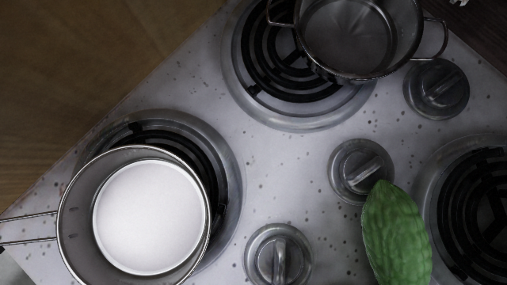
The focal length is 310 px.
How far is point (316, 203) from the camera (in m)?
0.235
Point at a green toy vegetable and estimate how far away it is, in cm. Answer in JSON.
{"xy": [398, 212], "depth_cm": 19.8}
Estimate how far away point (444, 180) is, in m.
0.232
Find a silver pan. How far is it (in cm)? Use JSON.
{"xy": [116, 214], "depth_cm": 21.5}
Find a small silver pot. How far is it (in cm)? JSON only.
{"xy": [328, 32], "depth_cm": 23.3}
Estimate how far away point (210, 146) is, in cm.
23.5
